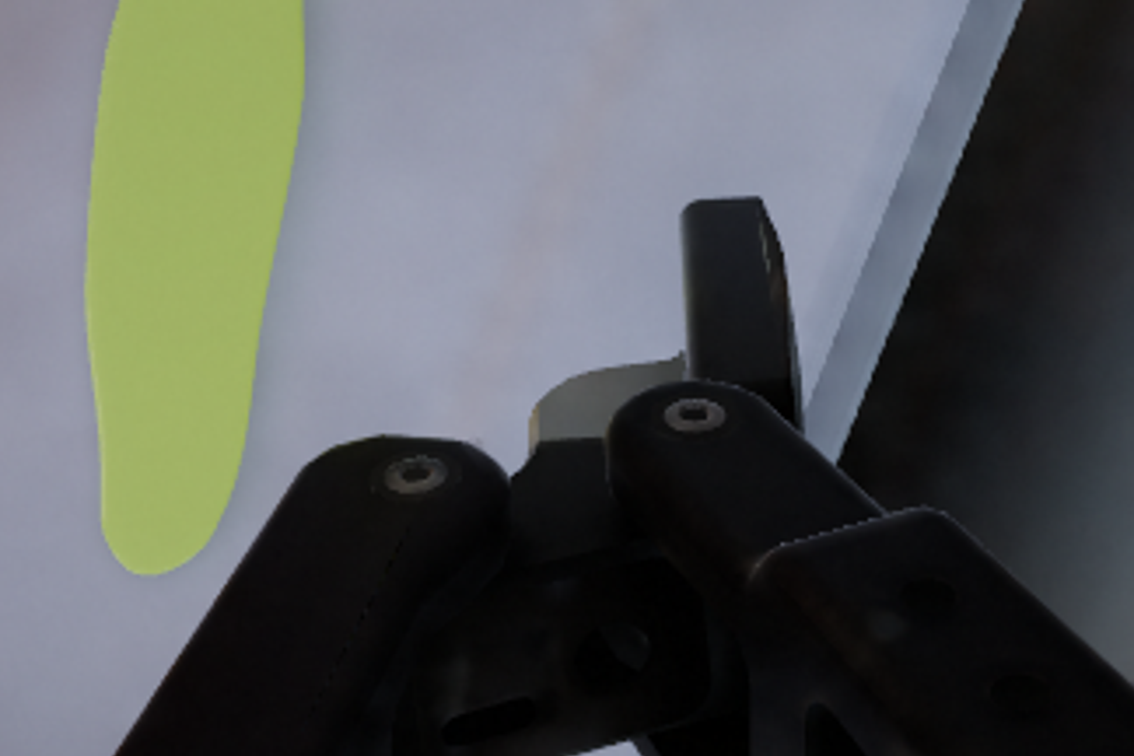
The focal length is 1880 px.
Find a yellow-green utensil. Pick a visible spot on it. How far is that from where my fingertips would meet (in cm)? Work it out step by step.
Where the fingertips would meet: pixel (1040, 265), depth ≈ 17.4 cm
Yellow-green utensil: pixel (159, 236), depth ≈ 23.5 cm
Ahead = object depth − fingertip depth = 23.5 − 17.4 = 6.1 cm
Right of the fingertips ≈ -9.7 cm
Down from the fingertips ≈ -0.7 cm
Straight-line distance = √(ahead² + right² + down²) = √(6.1² + (-9.7)² + (-0.7)²) = 11.5 cm
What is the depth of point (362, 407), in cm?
23.7
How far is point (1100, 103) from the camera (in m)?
0.489
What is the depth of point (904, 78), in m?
0.238
